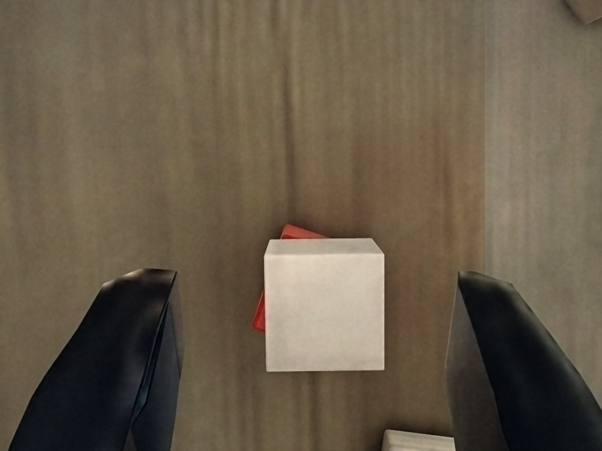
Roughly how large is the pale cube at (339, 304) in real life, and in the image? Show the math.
Physical size ≈ 2.8 cm
Edges: (264, 305), (384, 304)
Size in pixels = √((384 - 264)² + (305 - 304)²) = 120 px
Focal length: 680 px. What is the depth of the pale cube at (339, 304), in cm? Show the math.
Depth = focal length × physical size / size in pixels = 680 × 2.8 / 120 = 15.9 cm
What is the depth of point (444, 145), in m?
0.214
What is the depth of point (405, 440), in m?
0.216
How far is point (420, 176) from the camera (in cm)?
21.5
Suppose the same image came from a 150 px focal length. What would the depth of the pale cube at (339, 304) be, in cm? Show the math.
Depth = focal length × physical size / size in pixels = 150 × 2.8 / 120 = 3.5 cm
